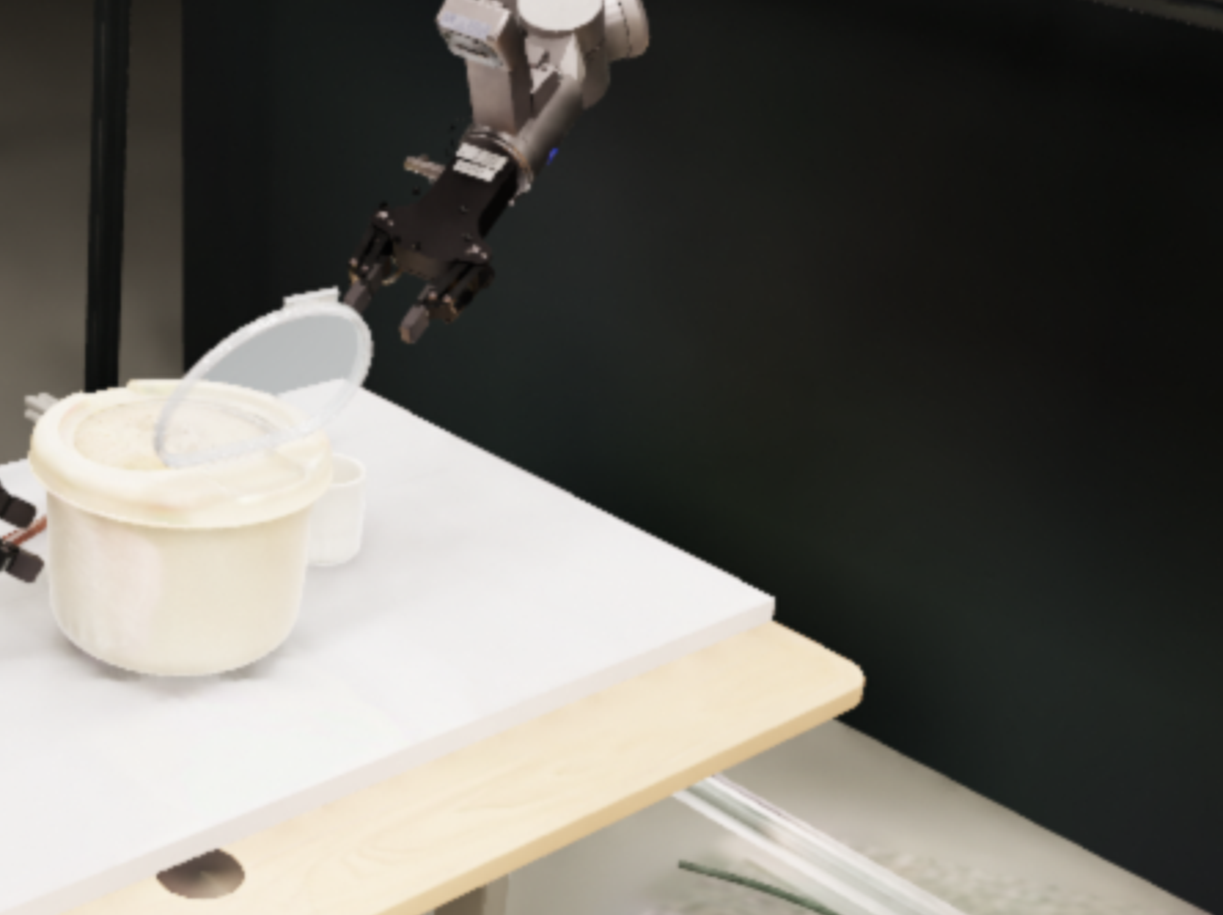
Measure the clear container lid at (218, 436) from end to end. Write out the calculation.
True span ≈ 21.2 cm
Edges: (69, 505), (368, 369)
Apparent span = √((368 - 69)² + (505 - 369)²) = 328 px
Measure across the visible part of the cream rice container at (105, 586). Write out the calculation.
True span ≈ 16.9 cm
Edges: (49, 581), (301, 592)
Apparent span = √((301 - 49)² + (592 - 581)²) = 252 px
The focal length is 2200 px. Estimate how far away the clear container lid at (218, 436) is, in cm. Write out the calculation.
Distance = focal length · true span / apparent span = 2200 · 21.2 / 328 = 142.2 cm
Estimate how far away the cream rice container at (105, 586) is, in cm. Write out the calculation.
Distance = focal length · true span / apparent span = 2200 · 16.9 / 252 = 147.5 cm
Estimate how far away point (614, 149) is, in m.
2.838
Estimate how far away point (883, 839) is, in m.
2.557
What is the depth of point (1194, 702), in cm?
237.9
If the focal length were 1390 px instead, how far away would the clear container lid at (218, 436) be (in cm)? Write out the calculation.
Distance = focal length · true span / apparent span = 1390 · 21.2 / 328 = 89.8 cm
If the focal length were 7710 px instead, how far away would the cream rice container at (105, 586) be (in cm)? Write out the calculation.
Distance = focal length · true span / apparent span = 7710 · 16.9 / 252 = 517.1 cm
